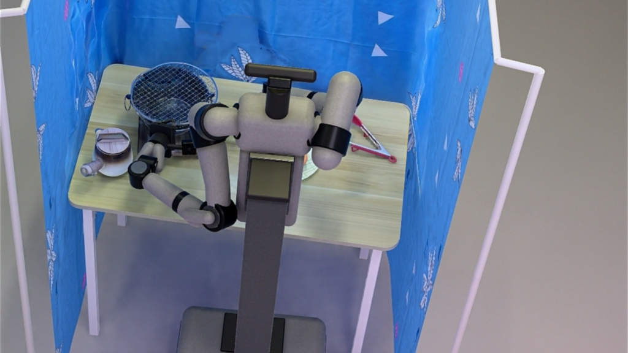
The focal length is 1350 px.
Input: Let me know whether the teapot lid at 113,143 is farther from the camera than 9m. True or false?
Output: False.
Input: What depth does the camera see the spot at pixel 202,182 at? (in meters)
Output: Approx. 4.06m.
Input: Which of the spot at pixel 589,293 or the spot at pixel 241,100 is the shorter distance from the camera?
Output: The spot at pixel 241,100.
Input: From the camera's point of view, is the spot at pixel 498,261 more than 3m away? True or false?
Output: True.
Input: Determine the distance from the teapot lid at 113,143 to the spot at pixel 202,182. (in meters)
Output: Approx. 0.29m.
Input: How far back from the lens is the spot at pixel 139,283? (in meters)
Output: Approx. 4.71m.
